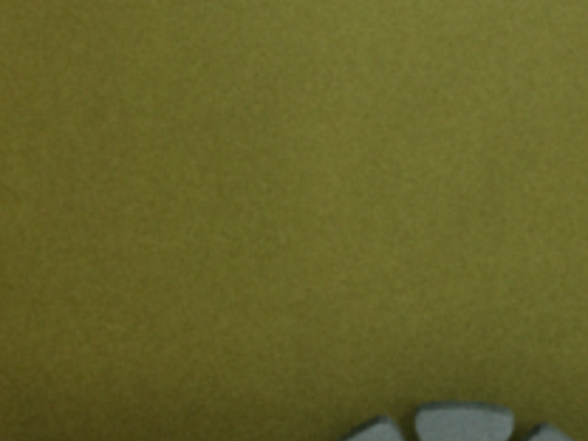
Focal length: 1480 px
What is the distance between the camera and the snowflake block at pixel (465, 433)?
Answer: 143 millimeters.
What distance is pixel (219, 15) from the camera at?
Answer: 126 millimeters.
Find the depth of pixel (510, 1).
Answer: 123 millimeters.
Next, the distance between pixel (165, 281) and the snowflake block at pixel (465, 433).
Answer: 33 millimeters.
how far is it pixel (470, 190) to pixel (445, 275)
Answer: 9 millimeters.
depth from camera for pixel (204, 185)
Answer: 134 millimeters.
